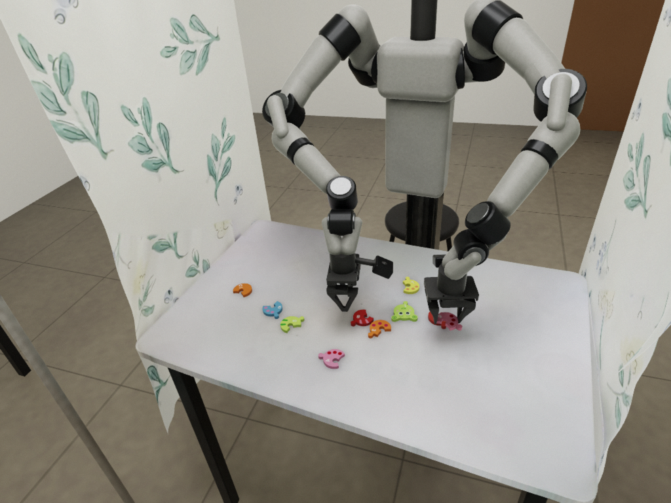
Q1. Guess how far pixel (662,438) is from the lens.
A1. It's 1.57 meters away.

Q2. Work out whether pixel (25,487) or pixel (424,56) is the more distant one.
A2. Pixel (25,487) is more distant.

Q3. What is the depth value of pixel (109,414)?
A3. About 1.80 meters.

Q4. the depth at pixel (520,248)?
A4. About 2.51 meters.

Q5. is pixel (601,501) further away than 3 meters from cam
A5. No

Q6. Pixel (348,473) is how far from pixel (109,414)?
A6. Best guess: 0.98 meters.

Q7. Pixel (25,487) from pixel (601,501), distance?
A7. ~1.91 meters

